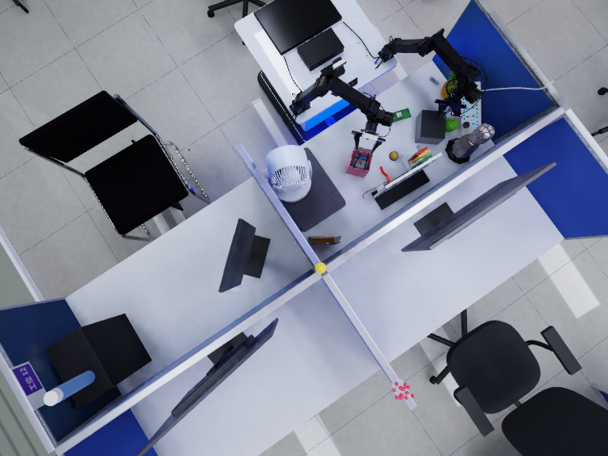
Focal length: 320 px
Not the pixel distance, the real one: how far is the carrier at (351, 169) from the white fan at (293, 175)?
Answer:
about 0.37 metres
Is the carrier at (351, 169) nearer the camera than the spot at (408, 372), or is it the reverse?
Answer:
the carrier at (351, 169)
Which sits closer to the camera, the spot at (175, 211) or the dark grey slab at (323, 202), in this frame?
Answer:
the dark grey slab at (323, 202)
